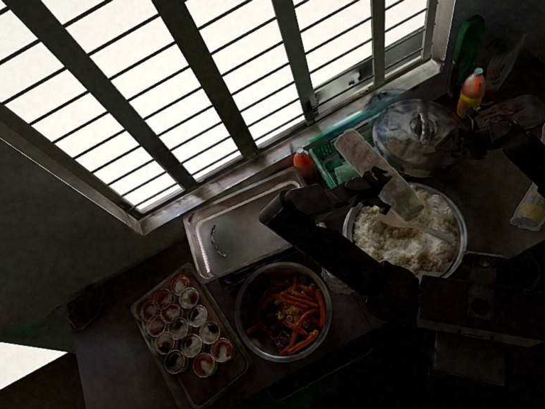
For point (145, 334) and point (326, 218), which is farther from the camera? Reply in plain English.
Point (145, 334) sits farther back.

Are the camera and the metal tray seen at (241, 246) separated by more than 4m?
nope

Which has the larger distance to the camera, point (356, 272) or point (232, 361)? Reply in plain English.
My answer is point (232, 361).

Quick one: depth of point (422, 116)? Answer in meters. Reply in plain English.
The camera is 1.60m from point (422, 116).

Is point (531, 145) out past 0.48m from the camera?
yep

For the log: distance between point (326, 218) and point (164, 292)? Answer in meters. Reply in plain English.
Roughly 0.93m in a straight line.

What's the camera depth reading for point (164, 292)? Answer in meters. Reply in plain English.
It's roughly 1.74m from the lens.

